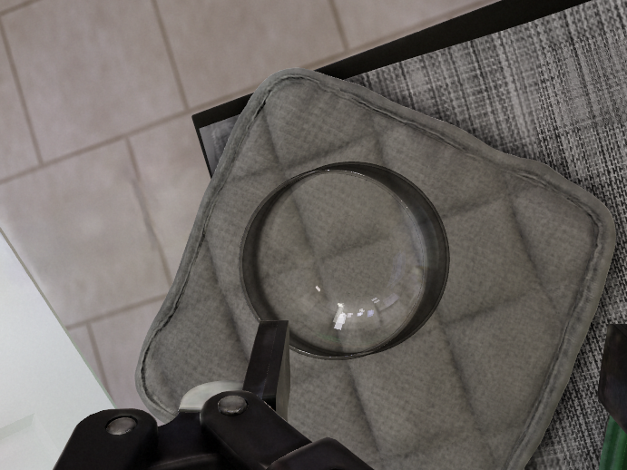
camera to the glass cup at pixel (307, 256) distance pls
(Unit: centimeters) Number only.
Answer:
32.7
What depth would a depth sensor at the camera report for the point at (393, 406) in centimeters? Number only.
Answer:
32.9
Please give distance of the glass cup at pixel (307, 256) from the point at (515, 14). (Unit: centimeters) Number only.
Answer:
16.7
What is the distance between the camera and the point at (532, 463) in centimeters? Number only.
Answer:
32.8
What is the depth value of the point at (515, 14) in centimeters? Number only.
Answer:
33.2
